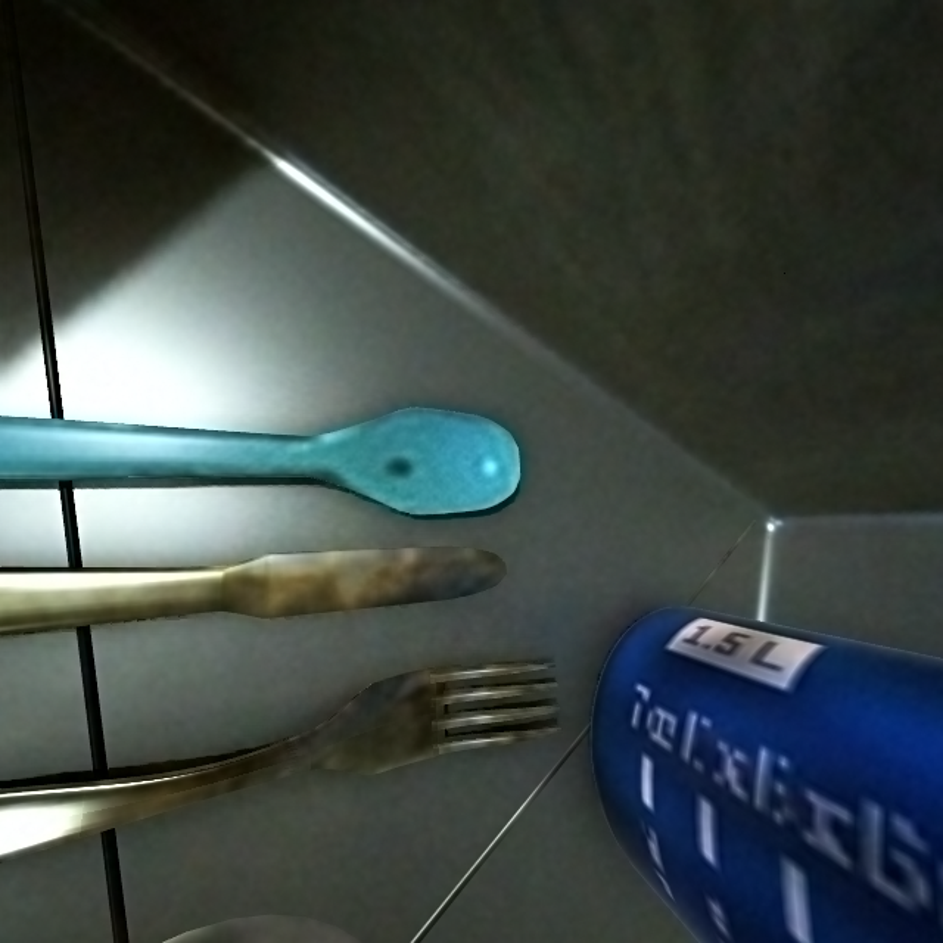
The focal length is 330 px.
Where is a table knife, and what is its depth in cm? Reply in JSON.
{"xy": [376, 587], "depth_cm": 10.4}
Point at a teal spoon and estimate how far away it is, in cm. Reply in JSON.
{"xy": [442, 472], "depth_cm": 11.9}
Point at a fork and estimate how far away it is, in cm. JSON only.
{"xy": [360, 735], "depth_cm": 9.2}
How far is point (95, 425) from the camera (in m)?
0.083
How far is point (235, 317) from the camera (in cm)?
10.6
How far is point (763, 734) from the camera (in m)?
0.079
